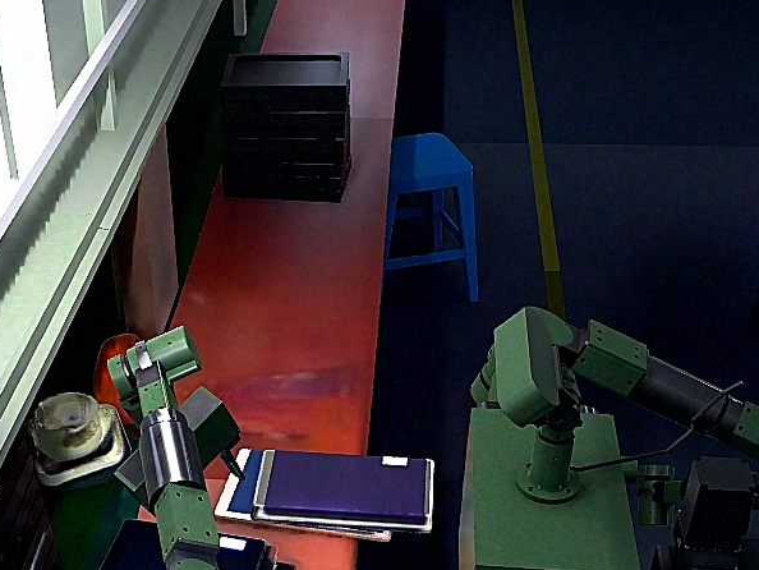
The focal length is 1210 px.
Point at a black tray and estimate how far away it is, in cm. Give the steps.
Pixel: (313, 133)
Edge pixels: (222, 134), (344, 130)
Size in the image = √((344 − 222)² + (134 − 130)²) = 122 px
Actual size ≈ 28.6 cm
Distance from the camera = focal length × actual size / size in the image = 1210 × 28.6 / 122 = 283.7 cm
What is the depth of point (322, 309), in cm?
252.1
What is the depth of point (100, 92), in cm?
224.7
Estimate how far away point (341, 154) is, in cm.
283.1
